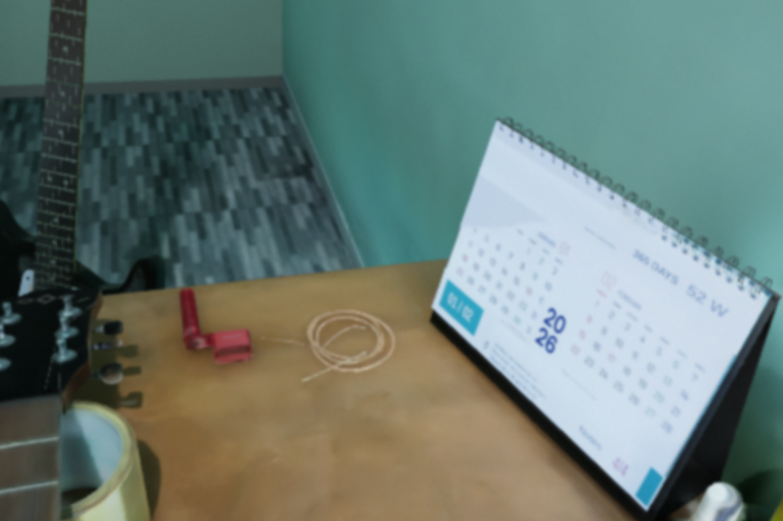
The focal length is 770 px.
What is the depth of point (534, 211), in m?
0.579
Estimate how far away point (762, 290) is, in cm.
44.5
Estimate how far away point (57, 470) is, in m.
0.410
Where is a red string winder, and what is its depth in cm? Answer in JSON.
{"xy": [227, 342], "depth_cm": 62.3}
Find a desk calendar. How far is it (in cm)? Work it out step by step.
Location: (543, 252)
Endpoints: (454, 242), (738, 423)
Size in pixels = sqrt((738 - 454)^2 + (423 - 242)^2) = 337 px
Real size ≈ 25.3 cm
Depth = focal length * real size / size in pixels = 770 * 25.3 / 337 = 57.8 cm
